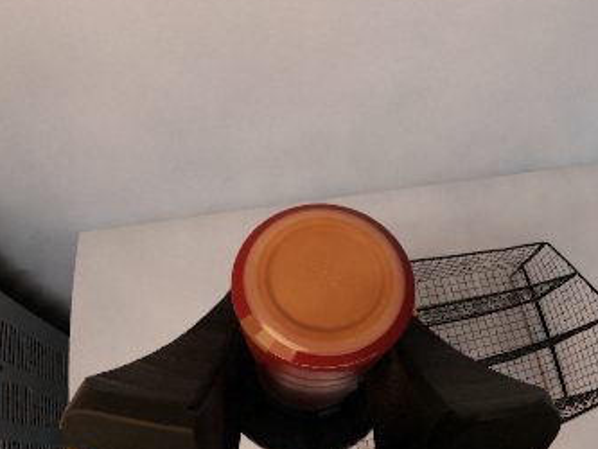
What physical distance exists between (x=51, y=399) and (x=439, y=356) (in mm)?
861

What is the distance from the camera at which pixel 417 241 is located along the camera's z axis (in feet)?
2.06

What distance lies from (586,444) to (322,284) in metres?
0.67

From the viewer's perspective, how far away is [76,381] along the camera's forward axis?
496mm

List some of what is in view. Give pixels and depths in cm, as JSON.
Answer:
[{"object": "dark soy sauce bottle", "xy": [309, 304], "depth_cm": 6.2}]

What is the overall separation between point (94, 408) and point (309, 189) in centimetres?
59.6

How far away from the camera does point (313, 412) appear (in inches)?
4.26

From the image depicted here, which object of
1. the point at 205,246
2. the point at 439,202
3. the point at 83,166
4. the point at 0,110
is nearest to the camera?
the point at 0,110

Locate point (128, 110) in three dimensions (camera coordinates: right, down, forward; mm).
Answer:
(-206, -133, 430)

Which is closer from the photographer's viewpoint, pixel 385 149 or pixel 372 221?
pixel 372 221

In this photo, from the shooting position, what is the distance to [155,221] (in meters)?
0.64

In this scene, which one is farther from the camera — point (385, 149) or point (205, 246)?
point (205, 246)

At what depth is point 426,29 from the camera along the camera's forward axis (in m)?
0.40

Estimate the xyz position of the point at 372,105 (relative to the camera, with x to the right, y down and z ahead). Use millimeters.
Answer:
(96, -156, 493)

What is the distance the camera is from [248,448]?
465 millimetres

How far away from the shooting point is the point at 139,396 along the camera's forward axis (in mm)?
52

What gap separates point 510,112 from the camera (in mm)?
541

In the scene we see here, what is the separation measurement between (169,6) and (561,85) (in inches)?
22.32
